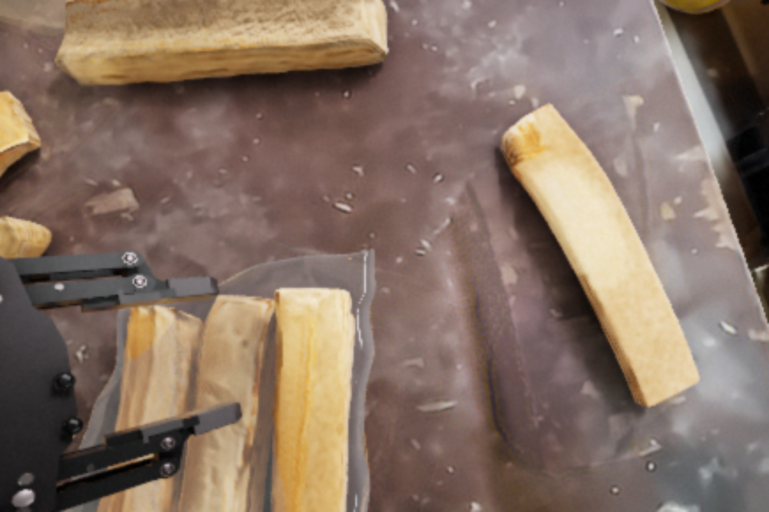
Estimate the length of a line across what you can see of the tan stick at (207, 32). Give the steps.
Actual size ≈ 18.7 cm
Endpoints: (61, 45), (387, 18)
Size in pixels = √((387 - 61)² + (45 - 18)²) = 327 px
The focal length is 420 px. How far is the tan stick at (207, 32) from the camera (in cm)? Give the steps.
Depth = focal length · actual size / size in pixels = 420 · 18.7 / 327 = 24.0 cm
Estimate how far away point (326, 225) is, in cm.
25.8
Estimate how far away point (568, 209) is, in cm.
24.3
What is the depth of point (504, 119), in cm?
26.3
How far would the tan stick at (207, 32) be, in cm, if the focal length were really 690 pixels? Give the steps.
Depth = focal length · actual size / size in pixels = 690 · 18.7 / 327 = 39.5 cm
